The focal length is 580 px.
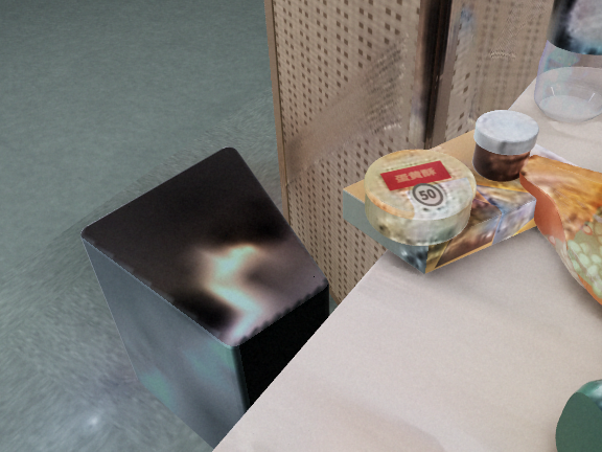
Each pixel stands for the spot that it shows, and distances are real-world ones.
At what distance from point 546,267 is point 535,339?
0.203 feet

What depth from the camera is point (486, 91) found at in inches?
31.70

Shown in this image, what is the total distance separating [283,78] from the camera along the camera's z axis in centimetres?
109.7

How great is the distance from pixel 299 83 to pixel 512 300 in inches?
29.58

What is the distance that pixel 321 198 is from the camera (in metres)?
1.126

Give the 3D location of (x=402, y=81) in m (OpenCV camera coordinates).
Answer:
(0.128, -0.183, 0.736)

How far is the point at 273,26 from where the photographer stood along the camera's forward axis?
1049 millimetres

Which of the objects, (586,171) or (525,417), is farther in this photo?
(586,171)

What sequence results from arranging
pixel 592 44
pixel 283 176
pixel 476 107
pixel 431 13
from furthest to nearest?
pixel 283 176, pixel 476 107, pixel 431 13, pixel 592 44

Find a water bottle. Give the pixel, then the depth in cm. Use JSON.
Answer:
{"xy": [569, 53], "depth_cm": 46.8}

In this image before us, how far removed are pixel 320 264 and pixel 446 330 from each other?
3.015 ft

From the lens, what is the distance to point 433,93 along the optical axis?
687 millimetres

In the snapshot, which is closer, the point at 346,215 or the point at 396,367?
the point at 396,367

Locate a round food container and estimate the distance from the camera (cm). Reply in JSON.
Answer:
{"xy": [395, 203], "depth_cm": 34.5}

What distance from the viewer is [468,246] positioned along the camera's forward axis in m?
0.384

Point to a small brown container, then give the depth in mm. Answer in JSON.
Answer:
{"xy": [482, 160], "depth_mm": 400}

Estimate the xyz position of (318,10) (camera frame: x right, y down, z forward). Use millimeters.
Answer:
(26, -325, 879)

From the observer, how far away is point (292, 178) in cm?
124.3

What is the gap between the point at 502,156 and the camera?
38.9 cm

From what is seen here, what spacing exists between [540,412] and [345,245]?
795 millimetres
